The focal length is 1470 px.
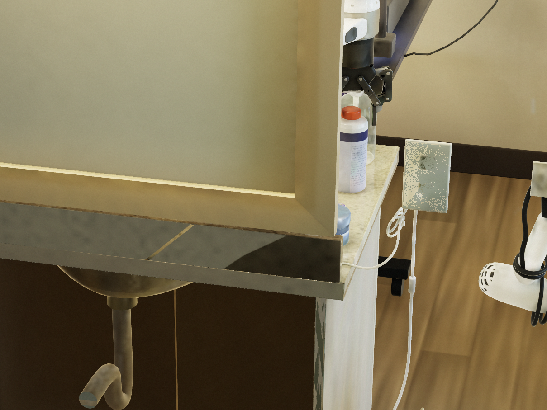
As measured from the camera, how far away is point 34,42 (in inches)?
89.91

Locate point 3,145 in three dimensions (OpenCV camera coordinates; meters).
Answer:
(-0.434, -0.095, 2.375)

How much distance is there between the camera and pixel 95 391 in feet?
8.37

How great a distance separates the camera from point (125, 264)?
2.41 m

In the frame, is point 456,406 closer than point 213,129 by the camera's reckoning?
No

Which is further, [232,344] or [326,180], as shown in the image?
[232,344]

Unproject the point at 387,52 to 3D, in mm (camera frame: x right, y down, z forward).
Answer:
(254, -341, 3286)

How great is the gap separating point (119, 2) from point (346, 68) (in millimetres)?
496

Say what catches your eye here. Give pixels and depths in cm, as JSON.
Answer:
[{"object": "white hair dryer", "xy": [531, 293], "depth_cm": 227.9}, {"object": "white cable", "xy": [401, 223], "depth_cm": 231.9}]

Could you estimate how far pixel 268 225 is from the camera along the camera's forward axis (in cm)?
231.8

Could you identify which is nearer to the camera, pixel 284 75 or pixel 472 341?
pixel 284 75

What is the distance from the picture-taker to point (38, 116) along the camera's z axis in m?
2.34

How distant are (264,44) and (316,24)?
0.296 feet

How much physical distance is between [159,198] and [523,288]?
1.930 ft

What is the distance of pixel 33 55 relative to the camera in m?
2.29

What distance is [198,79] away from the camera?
2.25 m

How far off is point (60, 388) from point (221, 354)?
1.282 ft

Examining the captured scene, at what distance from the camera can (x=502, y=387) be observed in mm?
3634
